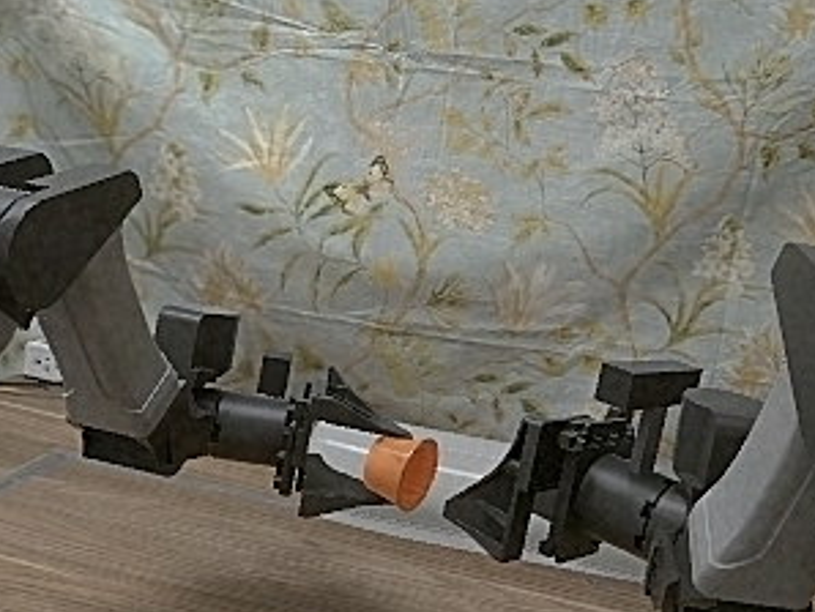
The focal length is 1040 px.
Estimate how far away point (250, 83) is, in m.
1.298
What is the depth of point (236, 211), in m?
1.306
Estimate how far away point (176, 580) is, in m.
0.927
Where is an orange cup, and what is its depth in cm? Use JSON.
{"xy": [400, 463], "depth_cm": 81.5}
